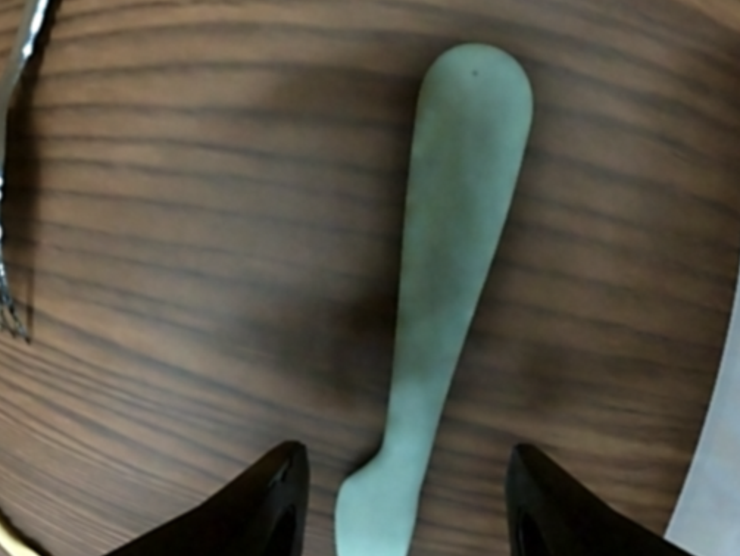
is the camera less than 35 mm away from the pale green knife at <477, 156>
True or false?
False.

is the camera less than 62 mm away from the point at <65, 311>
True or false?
False.

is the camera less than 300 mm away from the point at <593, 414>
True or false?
True.

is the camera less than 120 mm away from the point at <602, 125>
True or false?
True.

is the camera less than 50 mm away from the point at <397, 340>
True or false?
False.

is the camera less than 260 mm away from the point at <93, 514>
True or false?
True.

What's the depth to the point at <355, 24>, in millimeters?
85 mm.

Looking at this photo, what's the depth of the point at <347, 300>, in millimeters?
101 mm.

